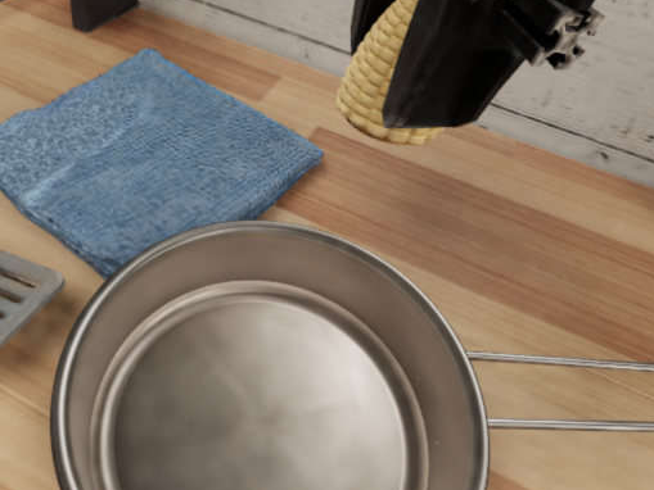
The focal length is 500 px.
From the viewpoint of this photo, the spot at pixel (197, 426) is thirteen centimetres away.
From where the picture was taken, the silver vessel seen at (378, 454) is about fourteen centimetres away.
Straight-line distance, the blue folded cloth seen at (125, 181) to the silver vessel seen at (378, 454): twelve centimetres.
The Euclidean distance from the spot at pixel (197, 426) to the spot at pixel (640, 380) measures fourteen centimetres.
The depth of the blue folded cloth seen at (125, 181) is seventeen centimetres.
